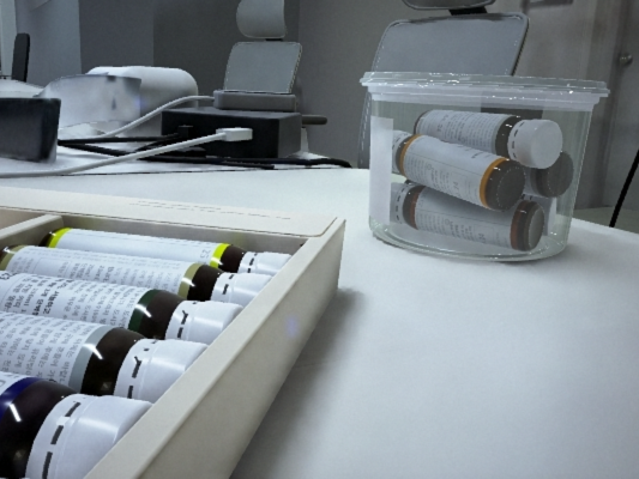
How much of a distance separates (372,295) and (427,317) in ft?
0.088

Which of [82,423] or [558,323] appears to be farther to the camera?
[558,323]

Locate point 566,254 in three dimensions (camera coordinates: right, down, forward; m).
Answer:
(0.118, 0.007, 0.313)

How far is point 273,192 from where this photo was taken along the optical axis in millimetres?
440

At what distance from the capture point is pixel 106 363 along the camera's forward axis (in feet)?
0.392

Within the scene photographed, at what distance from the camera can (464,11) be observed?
65.18 inches

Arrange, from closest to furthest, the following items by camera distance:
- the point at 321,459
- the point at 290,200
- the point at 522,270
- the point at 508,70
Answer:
the point at 321,459 → the point at 522,270 → the point at 290,200 → the point at 508,70

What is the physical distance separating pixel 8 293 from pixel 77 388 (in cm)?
4.4

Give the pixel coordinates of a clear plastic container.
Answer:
(422, 159)

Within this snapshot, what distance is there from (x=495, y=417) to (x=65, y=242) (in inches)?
5.23

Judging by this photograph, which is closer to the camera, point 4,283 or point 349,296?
point 4,283

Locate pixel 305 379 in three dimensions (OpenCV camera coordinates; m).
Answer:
(-0.004, 0.036, 0.169)

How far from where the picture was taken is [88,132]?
2.573 ft

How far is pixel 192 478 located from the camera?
0.100 meters

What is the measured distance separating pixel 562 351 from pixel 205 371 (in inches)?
5.04

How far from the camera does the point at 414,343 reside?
19.6cm

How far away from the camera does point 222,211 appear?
0.233 m

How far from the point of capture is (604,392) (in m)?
0.171
